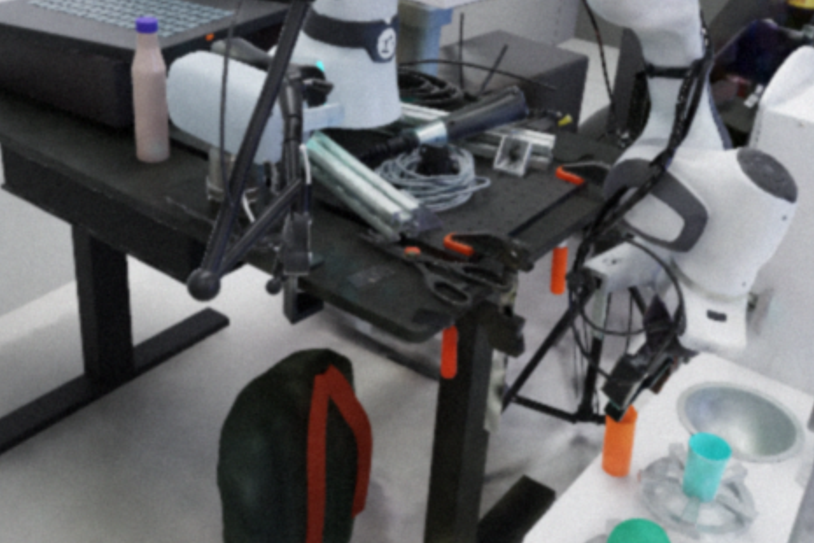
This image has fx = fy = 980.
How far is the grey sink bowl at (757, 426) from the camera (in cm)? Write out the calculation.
Real size ~ 16.3 cm
Opposite edges: (682, 392), (799, 450)
Size in pixels = sqrt((799 - 682)**2 + (450 - 392)**2) = 131 px
Distance from the camera = focal length * real size / size in pixels = 980 * 16.3 / 131 = 121.9 cm
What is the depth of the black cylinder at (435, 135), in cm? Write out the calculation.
Real size ~ 22.5 cm
Opposite edges: (371, 162), (524, 100)
Size in pixels = sqrt((524 - 371)**2 + (162 - 100)**2) = 165 px
Distance from the camera = focal length * real size / size in pixels = 980 * 22.5 / 165 = 133.6 cm
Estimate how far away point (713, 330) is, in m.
0.975
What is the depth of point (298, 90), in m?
0.933
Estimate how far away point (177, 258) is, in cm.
135.9
